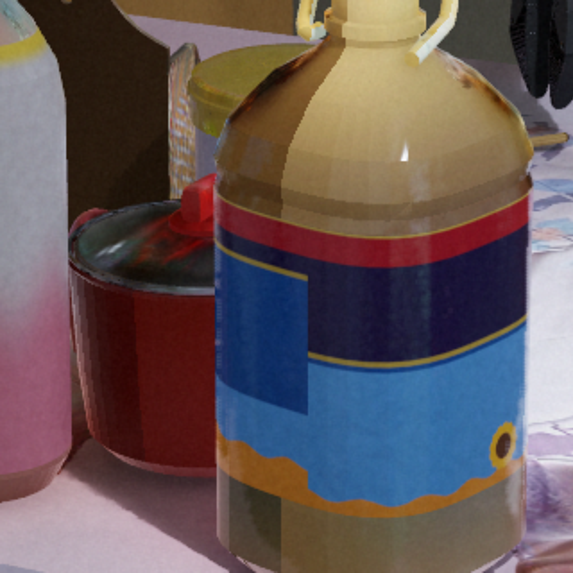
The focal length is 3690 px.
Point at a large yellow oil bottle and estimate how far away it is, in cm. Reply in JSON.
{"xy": [405, 380], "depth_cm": 191.0}
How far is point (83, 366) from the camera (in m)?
2.134
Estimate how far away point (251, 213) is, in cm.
191.7
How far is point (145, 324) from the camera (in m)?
2.079
